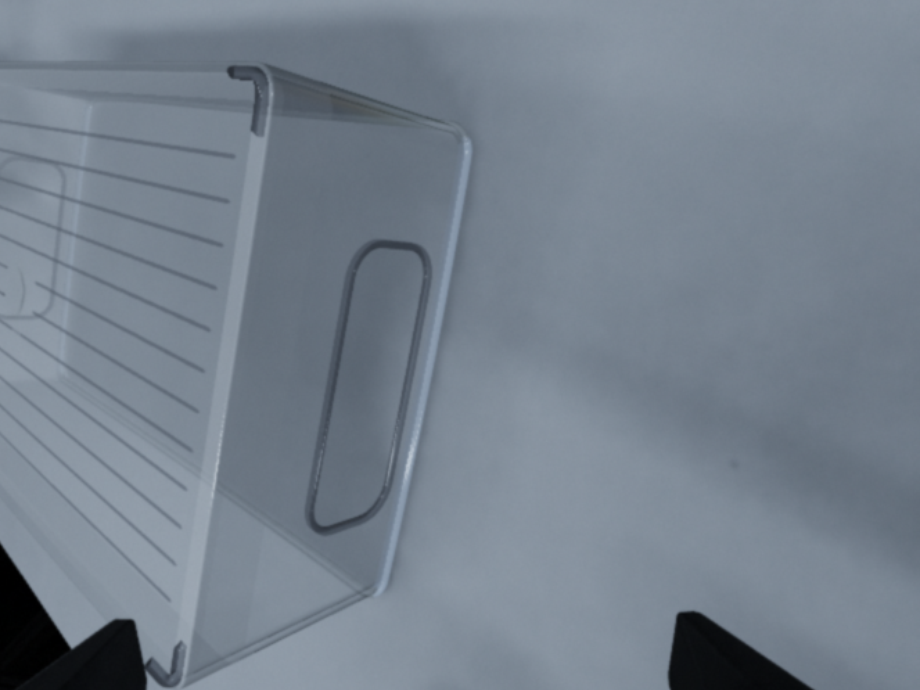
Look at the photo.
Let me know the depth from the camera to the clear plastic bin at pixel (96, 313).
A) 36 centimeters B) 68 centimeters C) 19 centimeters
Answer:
C)
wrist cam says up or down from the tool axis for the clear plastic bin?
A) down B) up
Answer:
B)
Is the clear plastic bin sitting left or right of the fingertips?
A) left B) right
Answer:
A)
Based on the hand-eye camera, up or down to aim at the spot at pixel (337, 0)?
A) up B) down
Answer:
A)
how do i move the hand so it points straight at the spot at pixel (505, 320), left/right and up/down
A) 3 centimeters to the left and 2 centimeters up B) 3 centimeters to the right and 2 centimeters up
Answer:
B)
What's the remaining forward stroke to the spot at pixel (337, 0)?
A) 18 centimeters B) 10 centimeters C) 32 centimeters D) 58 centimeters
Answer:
A)
